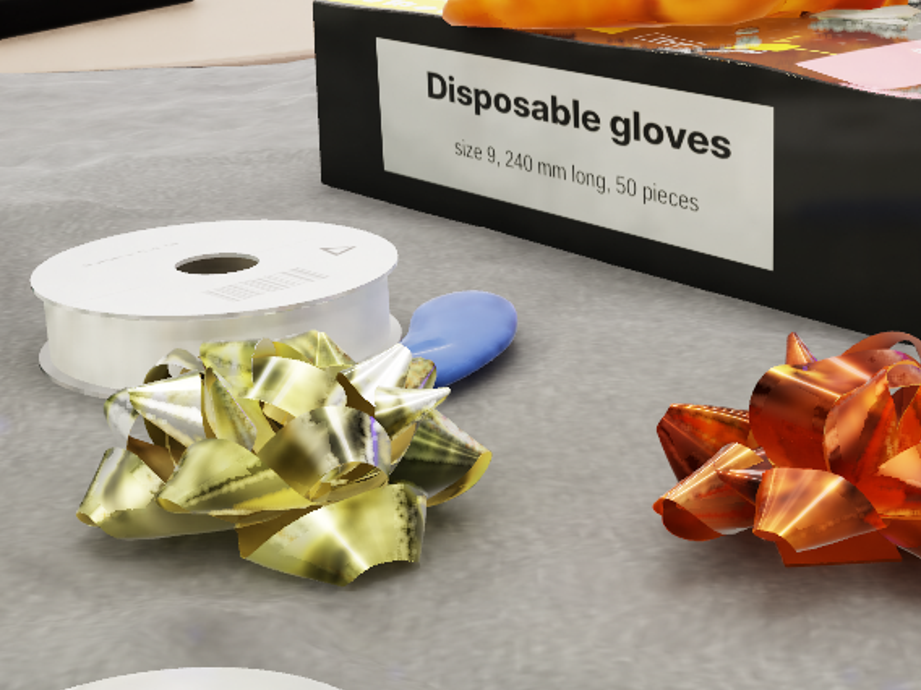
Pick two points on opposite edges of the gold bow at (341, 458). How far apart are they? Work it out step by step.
True span: about 6.7 cm
Opposite edges: (103, 408), (471, 486)
Span in pixels = sqrt((471 - 103)^2 + (486 - 408)^2) = 376 px
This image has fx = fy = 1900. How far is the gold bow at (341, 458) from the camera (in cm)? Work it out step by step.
Depth = focal length * true span / span in pixels = 1900 * 6.7 / 376 = 33.9 cm
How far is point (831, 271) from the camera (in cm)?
44.5
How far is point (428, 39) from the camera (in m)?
0.54
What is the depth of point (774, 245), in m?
0.46
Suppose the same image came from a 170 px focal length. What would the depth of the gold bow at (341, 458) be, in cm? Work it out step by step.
Depth = focal length * true span / span in pixels = 170 * 6.7 / 376 = 3.0 cm
